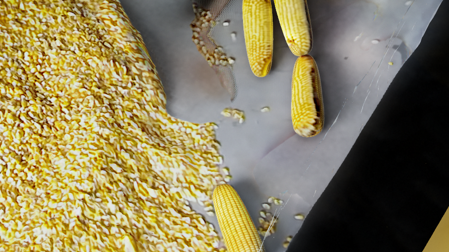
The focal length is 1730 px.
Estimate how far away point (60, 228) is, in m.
2.784
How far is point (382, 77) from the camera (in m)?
3.087
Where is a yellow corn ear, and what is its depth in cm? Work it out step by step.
Pixel: (301, 106)
Opposite edges: (291, 95), (322, 95)
Size in pixels = 322 − 291 = 31 px
True size ≈ 5.4 cm
Distance from the camera = focal length × true size / size in pixels = 1730 × 5.4 / 31 = 301.4 cm
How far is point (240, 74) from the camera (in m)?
3.059
